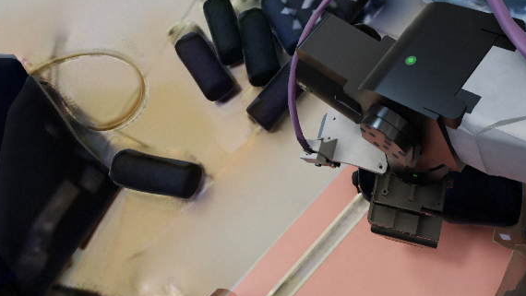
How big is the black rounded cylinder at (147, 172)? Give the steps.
True size ≈ 16.6 cm
Endpoints: (110, 164), (199, 184)
Size in the image = √((199 - 110)² + (184 - 164)²) = 91 px
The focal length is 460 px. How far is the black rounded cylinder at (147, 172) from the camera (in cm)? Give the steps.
Depth = focal length × true size / size in the image = 460 × 16.6 / 91 = 83.9 cm
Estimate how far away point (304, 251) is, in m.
0.518
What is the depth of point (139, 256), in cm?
81.9
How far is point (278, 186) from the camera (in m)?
0.824
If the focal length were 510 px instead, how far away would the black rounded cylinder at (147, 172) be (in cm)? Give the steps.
Depth = focal length × true size / size in the image = 510 × 16.6 / 91 = 93.0 cm
